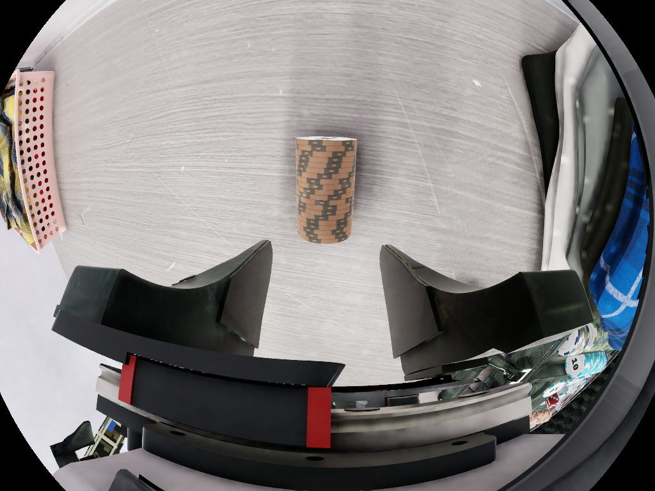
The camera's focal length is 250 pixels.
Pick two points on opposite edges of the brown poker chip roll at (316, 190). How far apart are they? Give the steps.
True span ≈ 4.0 cm
Endpoints: (296, 190), (354, 190)
Span in pixels = 354 − 296 = 58 px
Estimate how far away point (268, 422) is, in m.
0.02
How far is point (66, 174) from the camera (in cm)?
21.3
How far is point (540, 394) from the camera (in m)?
0.21
